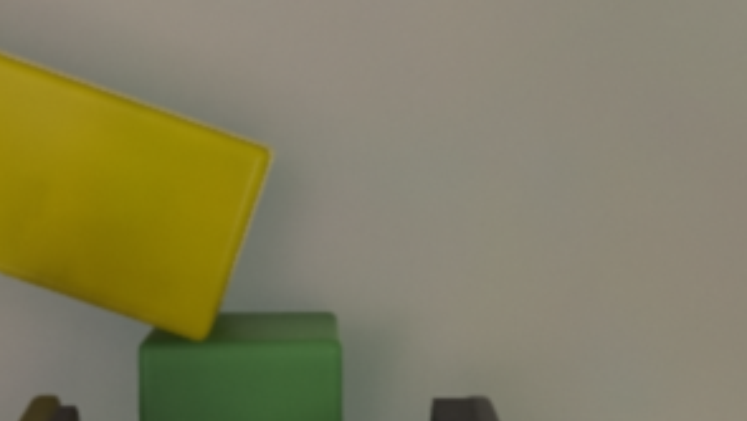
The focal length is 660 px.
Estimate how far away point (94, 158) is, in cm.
9.1
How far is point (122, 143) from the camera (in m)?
0.091
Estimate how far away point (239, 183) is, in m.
0.091
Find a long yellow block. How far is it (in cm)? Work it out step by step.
Location: (54, 188)
Edge pixels: (9, 276), (77, 76)
Size in the image = sqrt((77 - 9)^2 + (276 - 76)^2) = 211 px
Actual size: about 2.9 cm
Depth = focal length * actual size / size in the image = 660 * 2.9 / 211 = 9.1 cm
